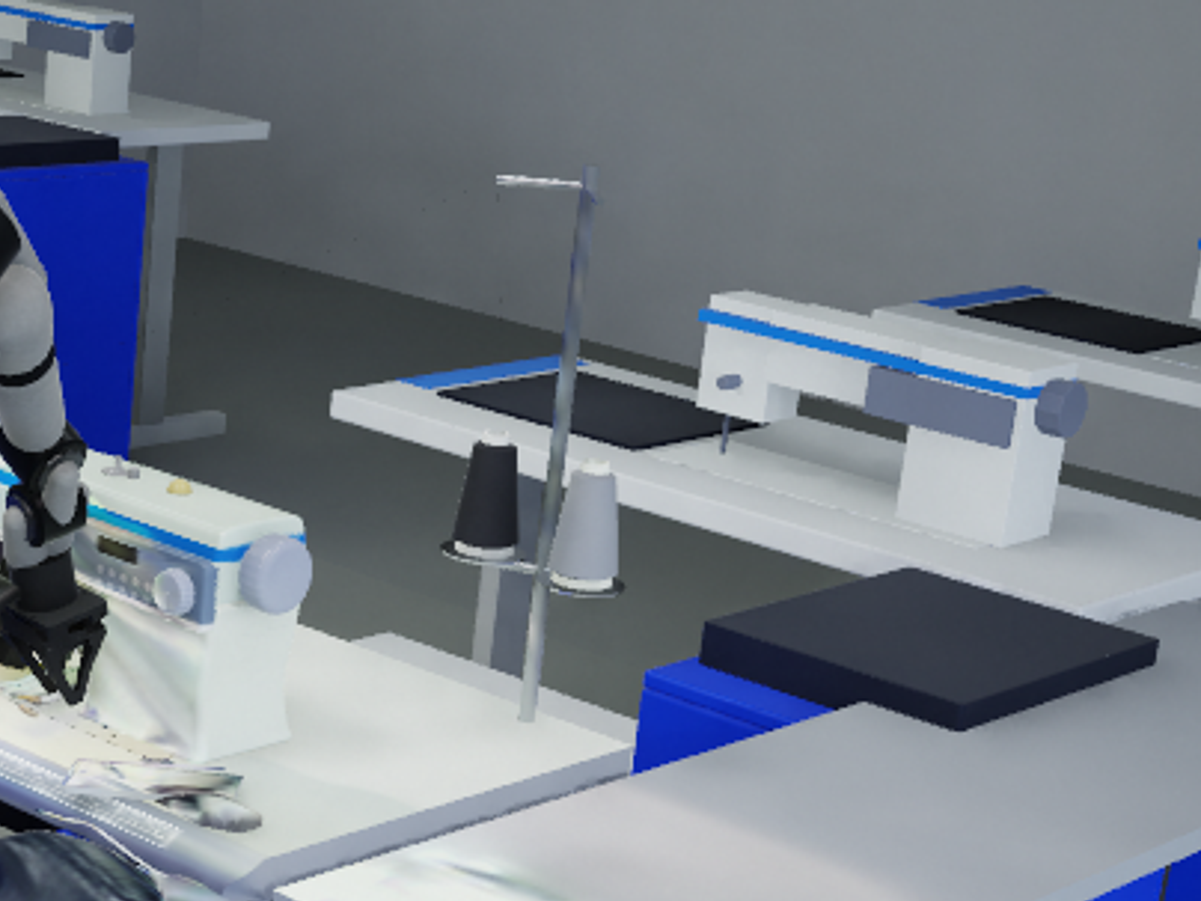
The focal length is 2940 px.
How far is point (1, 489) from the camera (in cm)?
280.5
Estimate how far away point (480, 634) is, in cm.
437.5
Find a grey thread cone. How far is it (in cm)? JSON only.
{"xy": [578, 542], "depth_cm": 271.9}
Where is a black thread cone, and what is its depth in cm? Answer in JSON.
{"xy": [486, 509], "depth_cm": 279.4}
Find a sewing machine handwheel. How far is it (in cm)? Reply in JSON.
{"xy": [280, 575], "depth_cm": 262.2}
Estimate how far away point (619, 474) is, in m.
3.855
